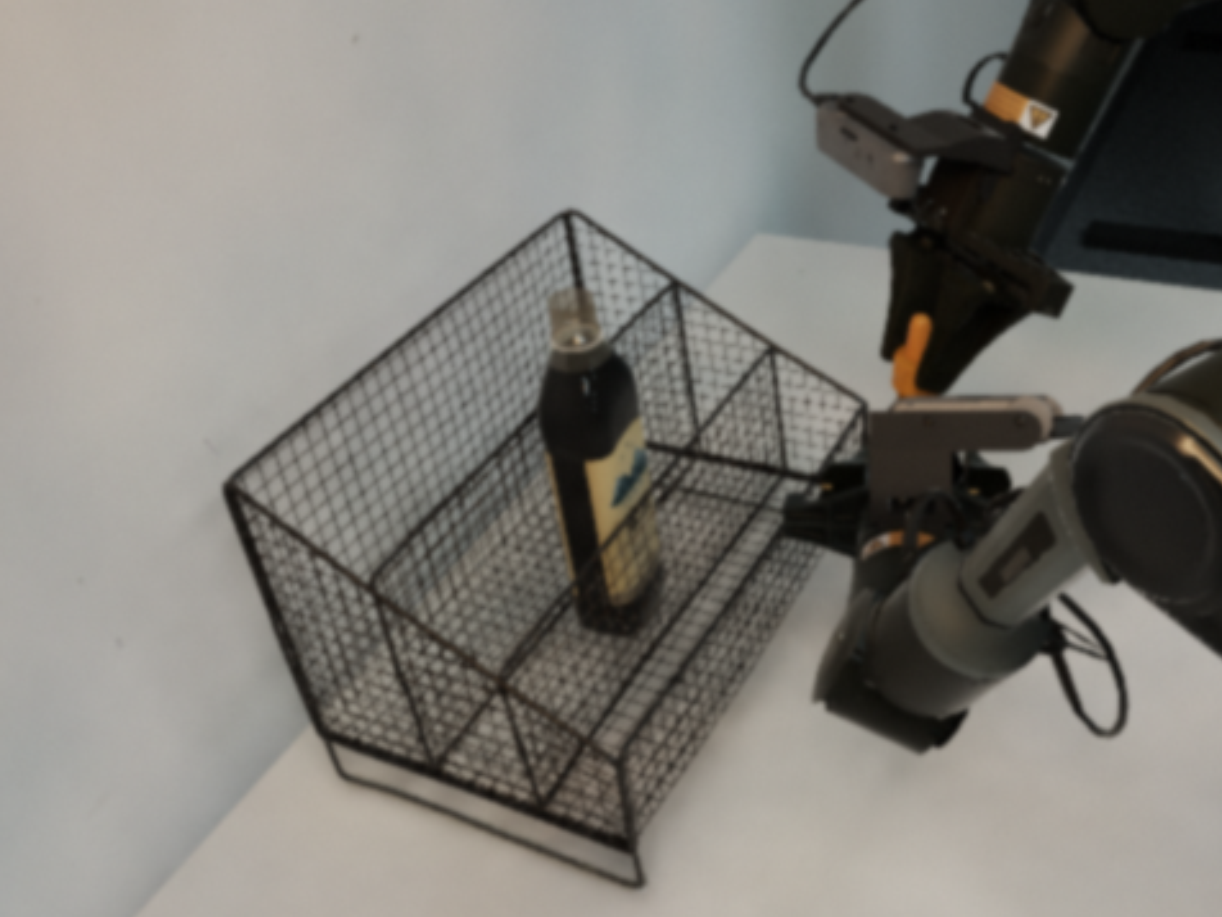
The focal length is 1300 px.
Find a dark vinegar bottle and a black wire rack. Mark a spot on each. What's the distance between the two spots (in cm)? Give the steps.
Dark vinegar bottle: at (578, 461), depth ≈ 77.5 cm
Black wire rack: at (455, 782), depth ≈ 76.7 cm
Gap across the image ≈ 20.3 cm
Depth gap = 77.5 - 76.7 = 0.8 cm
Distance = √(gap across the image² + depth gap²) = √(20.3² + 0.8²) = 20.3 cm
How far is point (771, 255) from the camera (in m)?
1.367
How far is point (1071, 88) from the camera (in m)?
0.657
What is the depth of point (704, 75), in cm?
122.4
